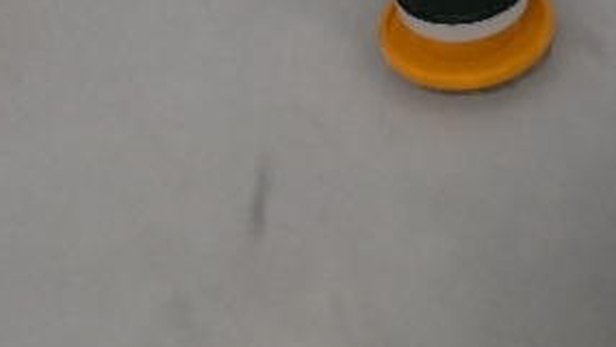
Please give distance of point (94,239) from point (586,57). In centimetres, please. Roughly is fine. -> 12
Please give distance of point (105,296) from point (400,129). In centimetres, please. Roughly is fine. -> 8
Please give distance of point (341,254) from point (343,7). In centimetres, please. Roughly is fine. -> 8
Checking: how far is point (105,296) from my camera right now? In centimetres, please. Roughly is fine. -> 24
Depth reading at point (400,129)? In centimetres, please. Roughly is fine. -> 26
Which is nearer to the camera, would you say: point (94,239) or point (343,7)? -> point (94,239)
